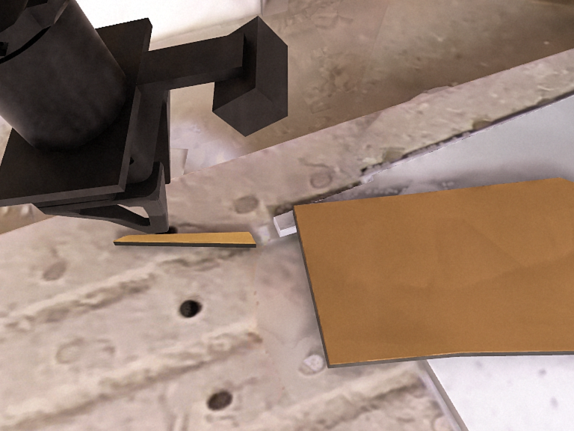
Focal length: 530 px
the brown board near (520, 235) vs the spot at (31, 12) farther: the brown board near (520, 235)
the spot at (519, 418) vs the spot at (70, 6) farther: the spot at (519, 418)
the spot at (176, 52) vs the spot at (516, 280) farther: the spot at (516, 280)
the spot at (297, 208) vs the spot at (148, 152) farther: the spot at (297, 208)
